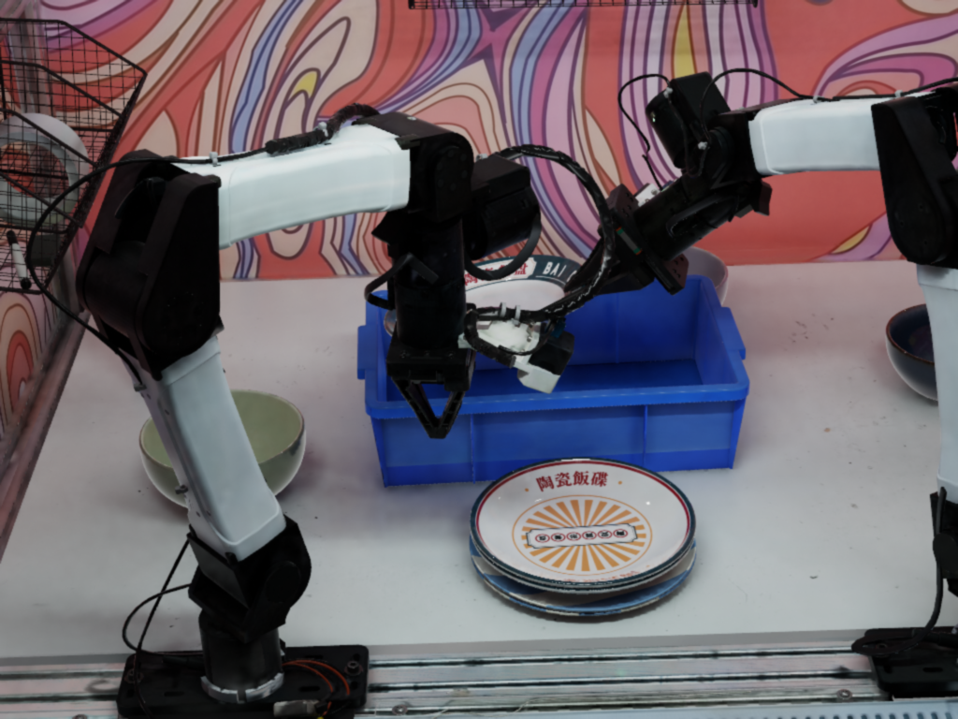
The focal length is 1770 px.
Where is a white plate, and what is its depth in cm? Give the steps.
Location: (558, 509)
Edges: (469, 522), (695, 522)
Size in pixels = 695 - 469 = 226 px
True size ≈ 20.0 cm
Distance = focal length × true size / size in pixels = 1770 × 20.0 / 226 = 156.6 cm
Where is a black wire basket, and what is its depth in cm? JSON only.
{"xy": [109, 154], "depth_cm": 162.7}
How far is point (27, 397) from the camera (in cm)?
196.7
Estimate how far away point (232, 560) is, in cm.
134.4
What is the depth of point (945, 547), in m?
1.382
